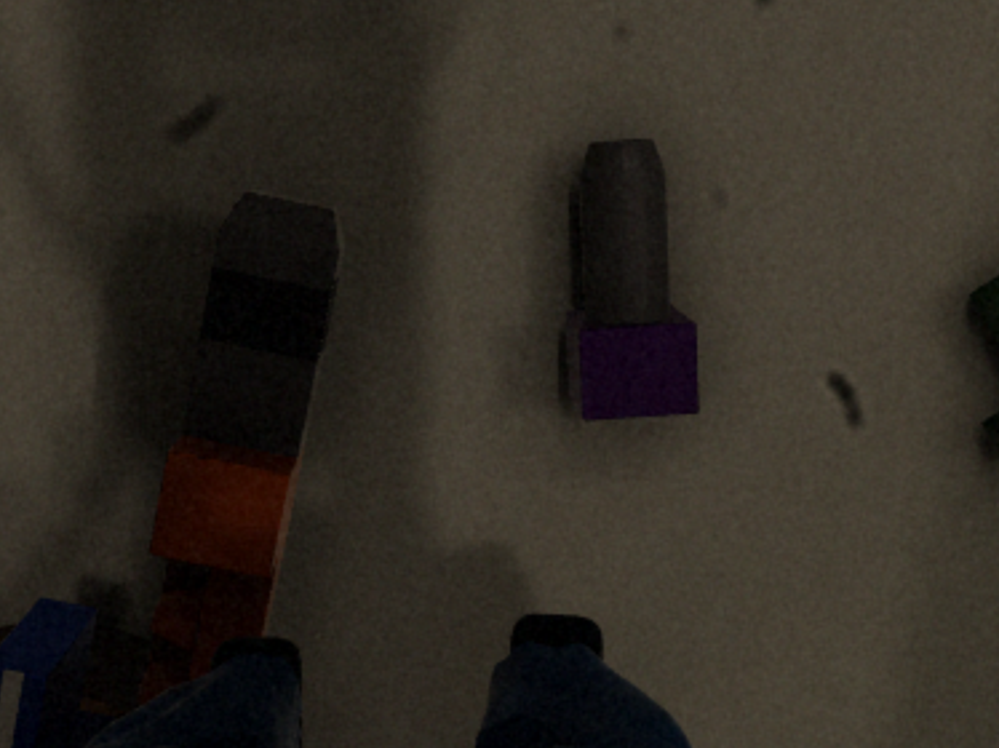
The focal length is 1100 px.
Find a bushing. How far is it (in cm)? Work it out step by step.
Location: (621, 260)
Edge pixels: (624, 139), (634, 416)
Size in the image = √((634 - 624)² + (416 - 139)²) = 277 px
Physical size ≈ 4.7 cm
Depth = focal length · physical size / size in the image = 1100 · 4.7 / 277 = 18.7 cm
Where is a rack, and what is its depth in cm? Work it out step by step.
Location: (273, 276)
Edge pixels: (176, 442), (298, 467)
Size in the image = √((298 - 176)² + (467 - 442)²) = 125 px
Physical size ≈ 1.8 cm
Depth = focal length · physical size / size in the image = 1100 · 1.8 / 125 = 15.8 cm
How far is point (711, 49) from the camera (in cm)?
19.8
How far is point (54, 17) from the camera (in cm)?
19.8
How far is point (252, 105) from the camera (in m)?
0.200
